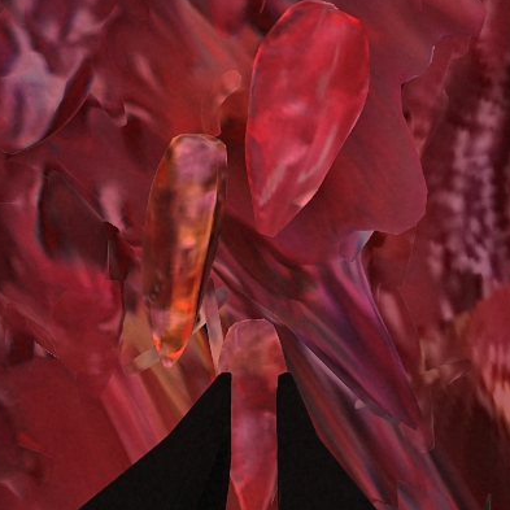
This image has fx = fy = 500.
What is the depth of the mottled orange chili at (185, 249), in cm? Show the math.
Actual span ≈ 2.3 cm
Opposite edges: (142, 244), (216, 254)
Apparent span = √((216 - 142)² + (254 - 244)²) = 75 px
Depth = focal length · actual span / apparent span = 500 · 2.3 / 75 = 15.3 cm
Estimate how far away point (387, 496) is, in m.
0.147
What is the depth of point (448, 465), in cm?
15.6
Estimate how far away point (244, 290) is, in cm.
17.7
